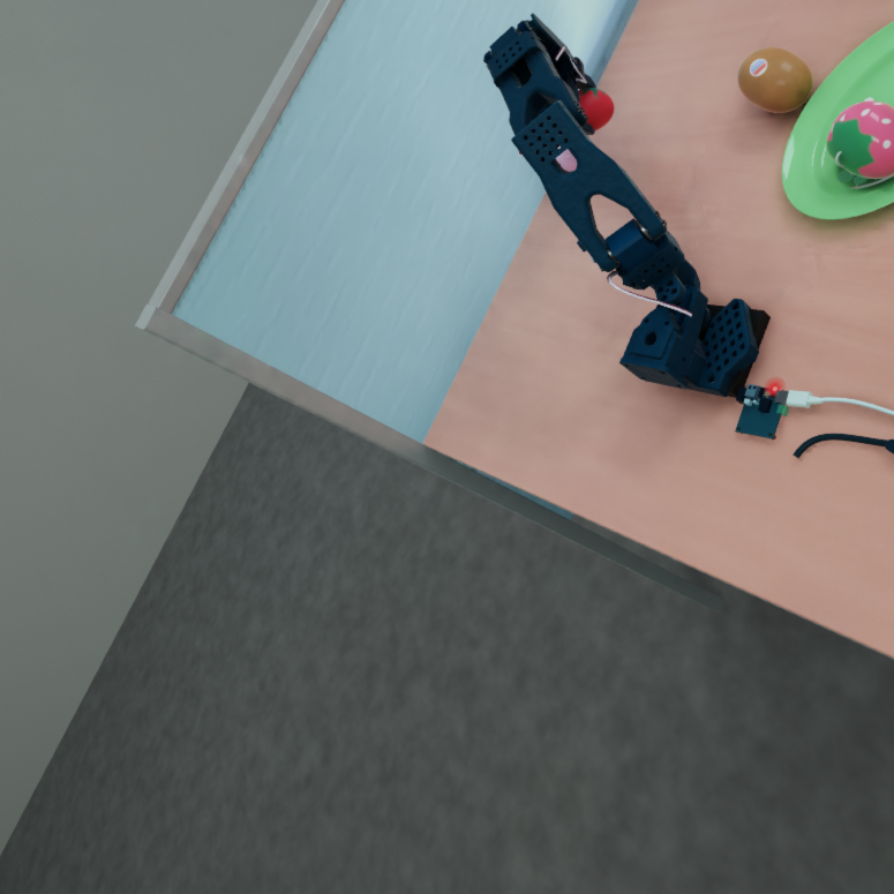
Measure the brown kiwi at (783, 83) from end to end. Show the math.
Actual size ~ 7.2 cm
Endpoints: (741, 63), (808, 96)
Size in pixels = sqrt((808 - 741)**2 + (96 - 63)**2) = 75 px
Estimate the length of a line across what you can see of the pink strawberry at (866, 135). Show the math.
Actual size ~ 7.4 cm
Endpoints: (856, 103), (883, 187)
Size in pixels = sqrt((883 - 856)**2 + (187 - 103)**2) = 88 px
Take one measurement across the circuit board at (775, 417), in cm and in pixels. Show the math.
Actual size ~ 5.0 cm
Endpoints: (772, 439), (783, 380)
Size in pixels = sqrt((783 - 772)**2 + (439 - 380)**2) = 60 px
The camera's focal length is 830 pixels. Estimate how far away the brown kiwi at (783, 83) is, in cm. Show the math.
Depth = focal length * actual size / size in pixels = 830 * 7.2 / 75 = 79.7 cm
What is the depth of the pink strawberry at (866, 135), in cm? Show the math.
Depth = focal length * actual size / size in pixels = 830 * 7.4 / 88 = 69.8 cm
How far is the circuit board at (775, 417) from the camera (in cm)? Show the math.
Depth = focal length * actual size / size in pixels = 830 * 5.0 / 60 = 69.2 cm
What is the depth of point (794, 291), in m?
0.72
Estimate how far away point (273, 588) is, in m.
2.31
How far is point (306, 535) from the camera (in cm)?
231.2
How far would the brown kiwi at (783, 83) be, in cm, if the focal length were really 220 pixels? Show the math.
Depth = focal length * actual size / size in pixels = 220 * 7.2 / 75 = 21.1 cm
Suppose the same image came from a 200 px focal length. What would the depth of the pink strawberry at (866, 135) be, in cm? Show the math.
Depth = focal length * actual size / size in pixels = 200 * 7.4 / 88 = 16.8 cm
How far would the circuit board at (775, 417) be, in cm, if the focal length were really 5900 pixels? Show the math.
Depth = focal length * actual size / size in pixels = 5900 * 5.0 / 60 = 491.7 cm
